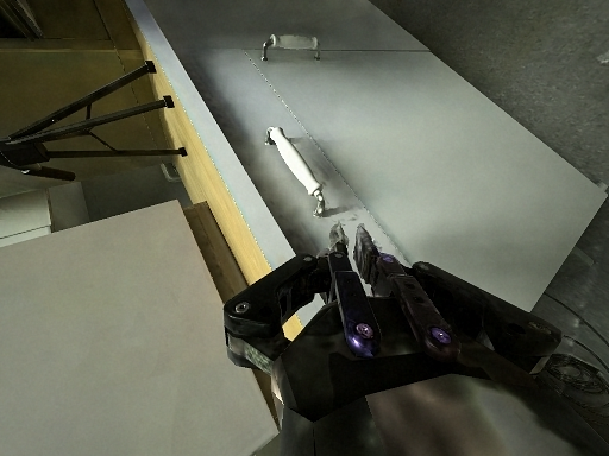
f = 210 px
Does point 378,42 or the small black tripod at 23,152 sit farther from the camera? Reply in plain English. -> Point 378,42, by depth.
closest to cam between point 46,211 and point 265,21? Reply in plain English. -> Point 265,21 is closer to the camera.
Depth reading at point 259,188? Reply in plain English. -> Around 10.2 in.
